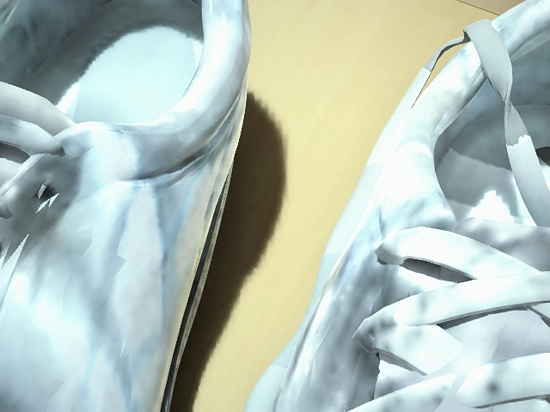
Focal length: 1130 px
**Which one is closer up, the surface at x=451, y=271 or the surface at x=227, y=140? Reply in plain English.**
The surface at x=451, y=271 is closest.

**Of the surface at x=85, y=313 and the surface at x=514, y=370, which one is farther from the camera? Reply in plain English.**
That's the surface at x=85, y=313.

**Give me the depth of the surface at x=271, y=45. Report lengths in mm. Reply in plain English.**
412 millimetres.

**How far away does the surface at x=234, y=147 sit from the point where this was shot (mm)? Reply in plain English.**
About 331 millimetres.

